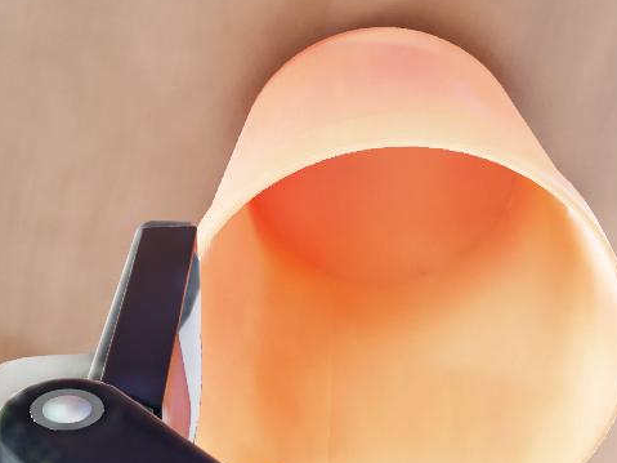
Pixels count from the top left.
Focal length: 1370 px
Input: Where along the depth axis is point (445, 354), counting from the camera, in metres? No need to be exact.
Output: 0.28m.
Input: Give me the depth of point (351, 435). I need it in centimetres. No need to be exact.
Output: 26cm.
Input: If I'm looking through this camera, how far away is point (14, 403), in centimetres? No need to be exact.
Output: 11cm.
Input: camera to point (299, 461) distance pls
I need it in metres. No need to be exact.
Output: 0.25m.
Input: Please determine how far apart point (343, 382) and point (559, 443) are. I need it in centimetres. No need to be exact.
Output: 5cm.
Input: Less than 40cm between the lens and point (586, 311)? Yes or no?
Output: Yes.
